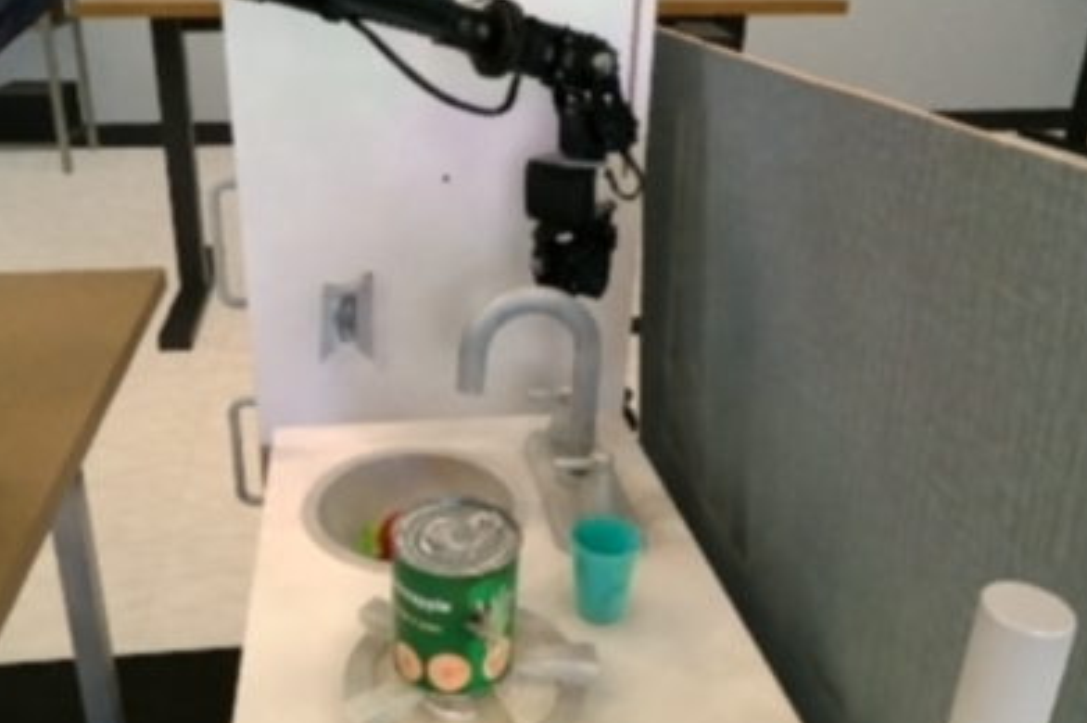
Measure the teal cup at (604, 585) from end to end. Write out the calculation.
Real size ~ 6.2 cm
Endpoints: (604, 517), (604, 624)
Apparent size = 624 - 517 = 107 px
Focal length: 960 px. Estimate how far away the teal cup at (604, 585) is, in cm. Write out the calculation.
Distance from the camera = focal length * real size / apparent size = 960 * 6.2 / 107 = 55.6 cm
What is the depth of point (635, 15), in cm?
70.1
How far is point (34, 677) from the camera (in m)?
1.214
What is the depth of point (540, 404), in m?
0.814
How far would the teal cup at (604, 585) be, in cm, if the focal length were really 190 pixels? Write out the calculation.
Distance from the camera = focal length * real size / apparent size = 190 * 6.2 / 107 = 11.0 cm
